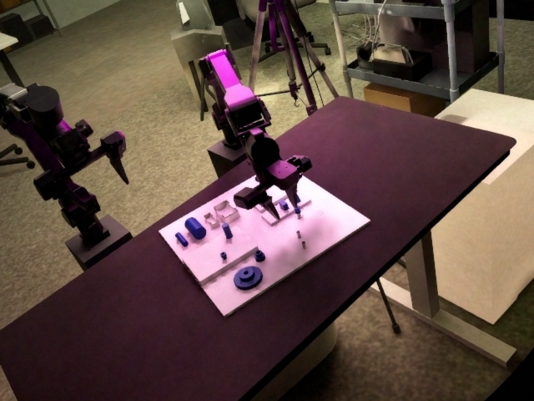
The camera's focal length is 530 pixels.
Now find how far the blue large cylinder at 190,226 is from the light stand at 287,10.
2.7 ft
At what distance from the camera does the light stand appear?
5.5 ft
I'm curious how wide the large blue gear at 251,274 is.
0.2 ft
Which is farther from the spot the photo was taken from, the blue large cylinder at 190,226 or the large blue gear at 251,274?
the blue large cylinder
